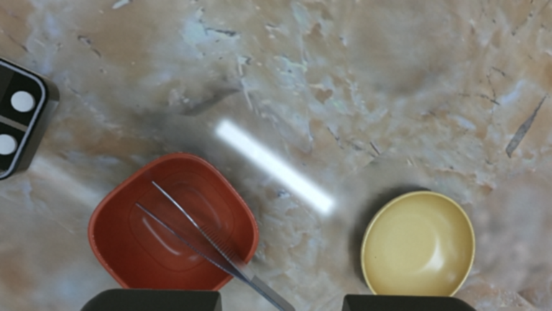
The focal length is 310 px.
<question>Determine whether the yellow round dish @ (428, 245) is positioned at a distance of less than 10 centimetres from the camera.</question>
<answer>Nope.</answer>
<question>From the camera's viewpoint, is pixel (548, 270) closer in than pixel (44, 32)?</question>
<answer>Nope.</answer>
<question>Estimate depth: pixel (379, 259). Give it in centimeters. A rough figure will do. Reply in plain English.</question>
<answer>Its depth is about 26 centimetres.</answer>
<question>I'd like to know the distance between the yellow round dish @ (428, 245) and the metal tweezers @ (237, 268). Give it in centimeters. A rough figure will do. Reply in plain English.</question>
<answer>I get 17 centimetres.</answer>
<question>Measured from the camera, is the metal tweezers @ (237, 268) farther than pixel (317, 255)?</question>
<answer>Nope.</answer>
